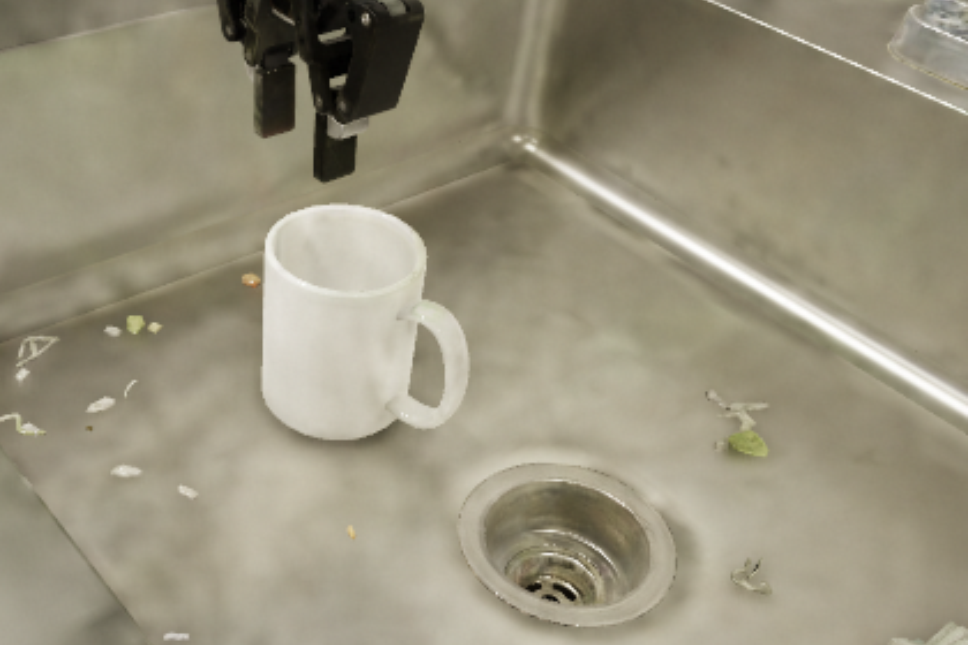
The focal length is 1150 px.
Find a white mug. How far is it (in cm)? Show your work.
Position in the image: (369, 256)
Endpoints: (365, 207), (365, 434)
Apparent size = 434 - 207 = 227 px
Actual size ≈ 12.4 cm
Distance from the camera = focal length · actual size / apparent size = 1150 · 12.4 / 227 = 62.8 cm
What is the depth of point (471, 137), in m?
0.868
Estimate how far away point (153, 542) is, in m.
0.566
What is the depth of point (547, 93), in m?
0.864
